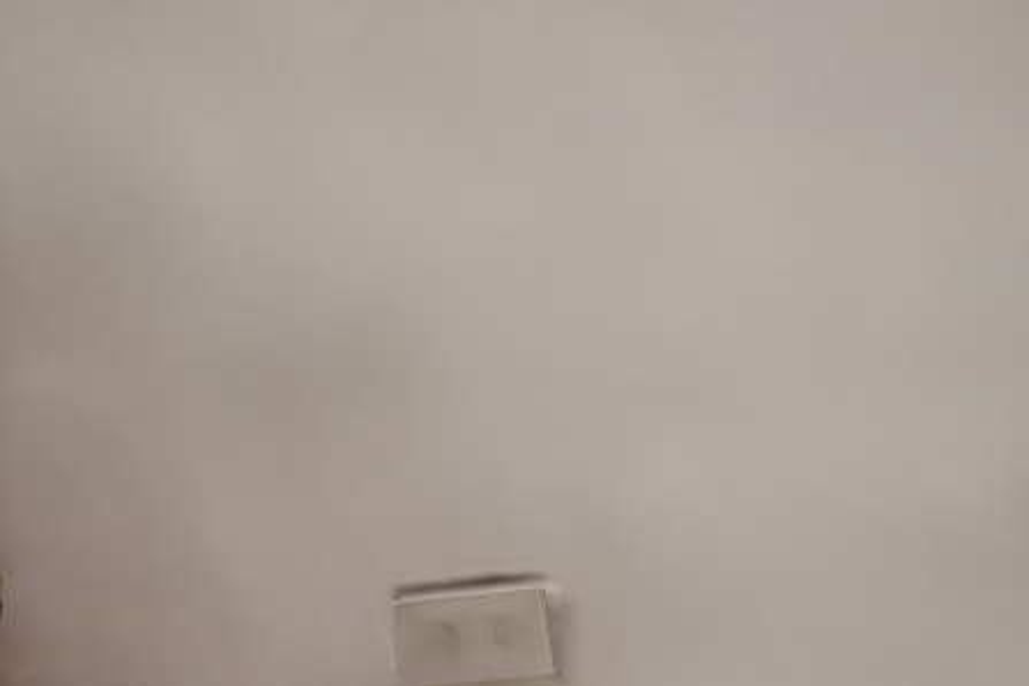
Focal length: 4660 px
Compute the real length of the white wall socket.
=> It measures roughly 0.12 m.
